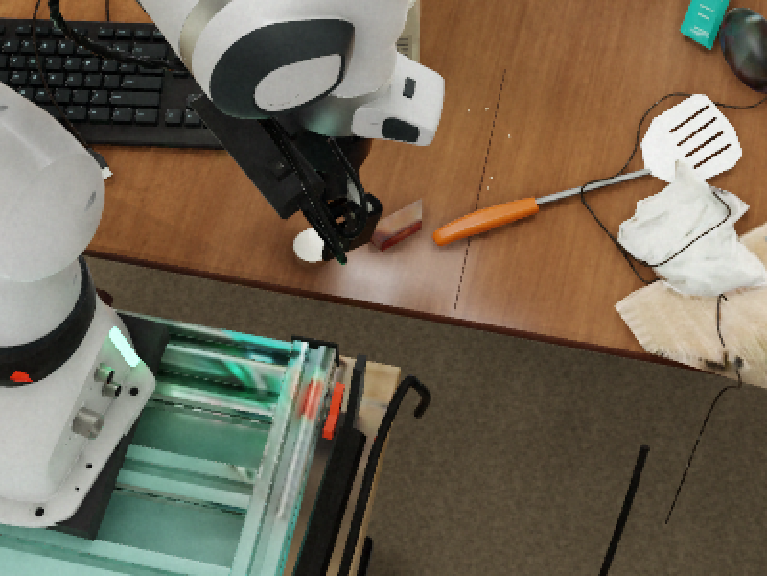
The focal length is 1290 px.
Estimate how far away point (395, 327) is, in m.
2.04
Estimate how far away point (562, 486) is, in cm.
193.0
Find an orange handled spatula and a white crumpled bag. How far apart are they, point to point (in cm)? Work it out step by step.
Orange handled spatula: at (664, 156), depth ≈ 126.0 cm
White crumpled bag: at (658, 237), depth ≈ 120.4 cm
Gap across the image ≈ 8.9 cm
Depth gap = 126.0 − 120.4 = 5.6 cm
Straight-line distance = √(gap across the image² + depth gap²) = √(8.9² + 5.6²) = 10.5 cm
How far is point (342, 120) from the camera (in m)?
1.02
